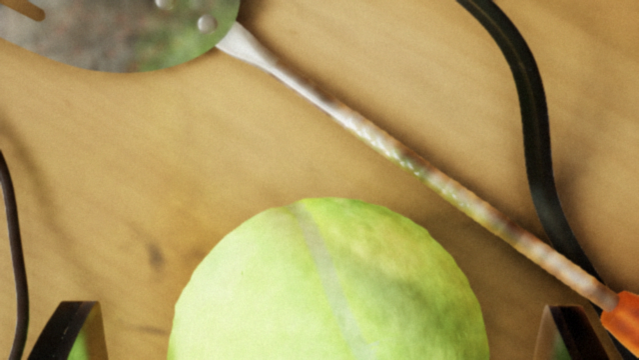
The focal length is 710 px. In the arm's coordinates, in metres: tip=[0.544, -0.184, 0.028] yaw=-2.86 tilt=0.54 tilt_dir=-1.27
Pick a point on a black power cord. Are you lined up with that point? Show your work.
Black power cord: at (534, 141)
Where the gripper would land: (320, 286)
Gap right in the picture: about 0.048 m
Gap up in the picture: about 0.034 m
Picture right, in the arm's axes = (cos(yaw), sin(yaw)) = (cos(-2.86), sin(-2.86)) = (-0.961, -0.278)
Picture up, in the arm's axes = (-sin(yaw), cos(yaw)) = (0.278, -0.961)
Move = gap right * picture right + gap up * picture up = 0.048 * (-0.961, -0.278) + 0.034 * (0.278, -0.961) = (-0.037, -0.046) m
Target = tip + move = (0.544, -0.184) + (-0.037, -0.046) = (0.507, -0.230) m
Distance to move = sqrt((-0.037)^2 + (-0.046)^2) = 0.059 m
Lined up (within 0.02 m)? 0.059 >= 0.02, so no
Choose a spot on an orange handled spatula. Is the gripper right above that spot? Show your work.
Orange handled spatula: at (137, 48)
Where the gripper would land: (320, 286)
Gap right in the picture: about -0.045 m
Gap up in the picture: about 0.058 m
Picture right, in the arm's axes = (cos(yaw), sin(yaw)) = (cos(-2.86), sin(-2.86)) = (-0.961, -0.278)
Picture up, in the arm's axes = (-sin(yaw), cos(yaw)) = (0.278, -0.961)
Move = gap right * picture right + gap up * picture up = -0.045 * (-0.961, -0.278) + 0.058 * (0.278, -0.961) = (0.059, -0.043) m
Target = tip + move = (0.544, -0.184) + (0.059, -0.043) = (0.603, -0.227) m
Distance to move = sqrt(0.059^2 + (-0.043)^2) = 0.073 m
Lined up (within 0.02 m)? 0.073 >= 0.02, so no
